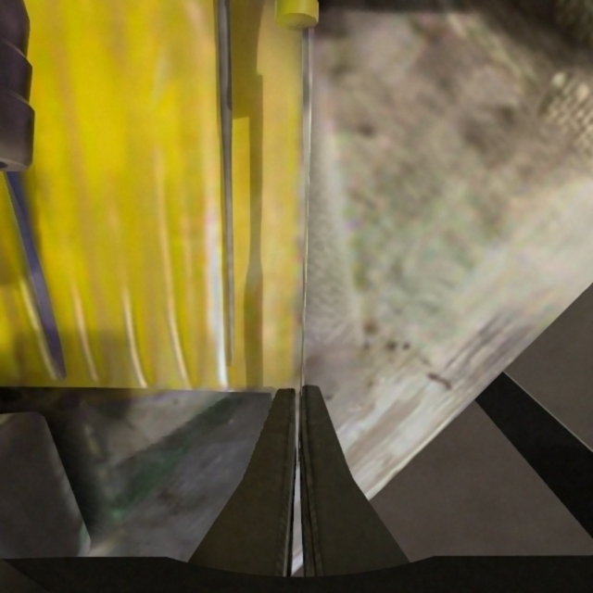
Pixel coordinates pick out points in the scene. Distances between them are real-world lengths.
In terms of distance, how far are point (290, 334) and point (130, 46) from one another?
0.085 m

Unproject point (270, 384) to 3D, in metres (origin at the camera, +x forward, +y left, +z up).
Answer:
(0.125, 0.009, -0.029)

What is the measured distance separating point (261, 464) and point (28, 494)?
0.085 meters

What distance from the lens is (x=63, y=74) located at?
0.091 metres

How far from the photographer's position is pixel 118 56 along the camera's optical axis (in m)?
0.090

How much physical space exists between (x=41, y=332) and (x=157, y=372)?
36mm

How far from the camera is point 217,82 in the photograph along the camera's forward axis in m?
0.094

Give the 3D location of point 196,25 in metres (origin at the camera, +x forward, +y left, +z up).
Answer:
(0.089, 0.023, 0.064)

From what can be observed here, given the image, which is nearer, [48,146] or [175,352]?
[48,146]

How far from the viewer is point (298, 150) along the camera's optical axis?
0.100 m

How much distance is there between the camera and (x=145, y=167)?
99 millimetres

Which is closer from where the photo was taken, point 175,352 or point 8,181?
point 8,181

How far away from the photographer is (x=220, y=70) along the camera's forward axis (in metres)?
0.090

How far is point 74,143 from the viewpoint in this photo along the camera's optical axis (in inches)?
3.77

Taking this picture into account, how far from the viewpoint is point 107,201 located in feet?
0.333

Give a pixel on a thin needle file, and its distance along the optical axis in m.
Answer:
[226,105], 0.093 m

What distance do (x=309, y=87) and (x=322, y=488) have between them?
7.6cm
